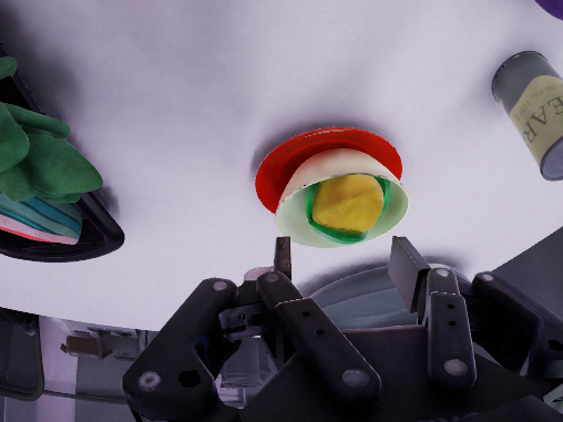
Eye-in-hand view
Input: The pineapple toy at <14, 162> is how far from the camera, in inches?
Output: ~4.1 in
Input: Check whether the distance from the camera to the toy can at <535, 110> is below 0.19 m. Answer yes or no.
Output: yes
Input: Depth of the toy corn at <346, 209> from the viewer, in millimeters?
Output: ~165 mm
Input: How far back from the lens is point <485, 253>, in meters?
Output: ~0.374 m
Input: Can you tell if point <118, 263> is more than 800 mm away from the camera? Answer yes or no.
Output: no
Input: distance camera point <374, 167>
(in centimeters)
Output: ~17.5 cm
